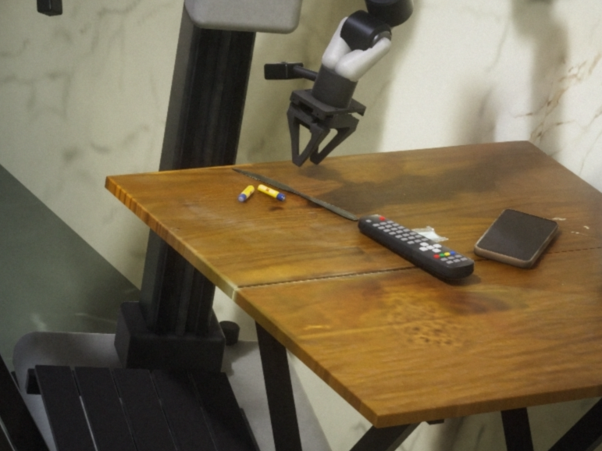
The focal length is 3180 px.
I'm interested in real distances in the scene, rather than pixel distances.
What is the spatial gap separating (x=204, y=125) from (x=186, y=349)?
39.1cm

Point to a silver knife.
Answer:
(266,180)

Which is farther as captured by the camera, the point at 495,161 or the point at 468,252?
the point at 495,161

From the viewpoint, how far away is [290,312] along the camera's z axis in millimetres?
4152

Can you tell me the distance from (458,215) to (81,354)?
0.940 m

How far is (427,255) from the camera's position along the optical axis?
4322 millimetres

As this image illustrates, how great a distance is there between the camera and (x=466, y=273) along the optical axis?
431.1 centimetres

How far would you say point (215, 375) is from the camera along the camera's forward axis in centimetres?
464.1

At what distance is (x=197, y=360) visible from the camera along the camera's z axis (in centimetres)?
518.5

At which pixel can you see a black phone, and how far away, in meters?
(511,243), 4.442 meters

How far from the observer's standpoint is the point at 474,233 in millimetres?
4483

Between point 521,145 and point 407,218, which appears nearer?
point 407,218

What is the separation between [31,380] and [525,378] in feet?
2.769

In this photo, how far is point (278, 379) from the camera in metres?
4.450

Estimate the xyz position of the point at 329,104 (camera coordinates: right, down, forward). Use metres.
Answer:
(0.040, -0.166, 4.389)

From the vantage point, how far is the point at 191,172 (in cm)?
452.7

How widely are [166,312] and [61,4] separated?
0.843m

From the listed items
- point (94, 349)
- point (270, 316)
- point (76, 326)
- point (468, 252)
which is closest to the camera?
point (270, 316)

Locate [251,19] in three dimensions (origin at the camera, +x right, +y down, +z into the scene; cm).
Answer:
(-7.5, -31.2, 482.3)
